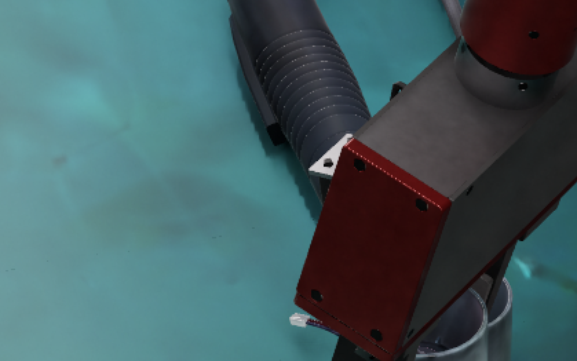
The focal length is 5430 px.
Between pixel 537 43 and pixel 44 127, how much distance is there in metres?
0.51

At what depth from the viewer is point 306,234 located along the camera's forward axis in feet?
7.61

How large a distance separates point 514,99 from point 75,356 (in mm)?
374

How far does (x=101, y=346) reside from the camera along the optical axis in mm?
2256

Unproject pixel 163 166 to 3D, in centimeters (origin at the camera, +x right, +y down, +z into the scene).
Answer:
(-5.4, -0.6, 235.7)

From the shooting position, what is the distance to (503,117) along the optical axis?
193.3 centimetres

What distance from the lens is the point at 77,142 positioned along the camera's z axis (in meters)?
2.37

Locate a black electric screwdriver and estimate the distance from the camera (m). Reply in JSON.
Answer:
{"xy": [295, 102], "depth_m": 2.342}

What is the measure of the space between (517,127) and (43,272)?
0.41m

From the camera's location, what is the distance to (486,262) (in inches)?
78.26

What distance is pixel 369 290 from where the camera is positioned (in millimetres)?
1935

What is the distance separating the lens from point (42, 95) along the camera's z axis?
7.863ft

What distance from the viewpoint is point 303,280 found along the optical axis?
1.95 m

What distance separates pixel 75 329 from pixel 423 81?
1.211ft

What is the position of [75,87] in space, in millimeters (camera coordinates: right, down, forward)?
(-94, -41, 2402)
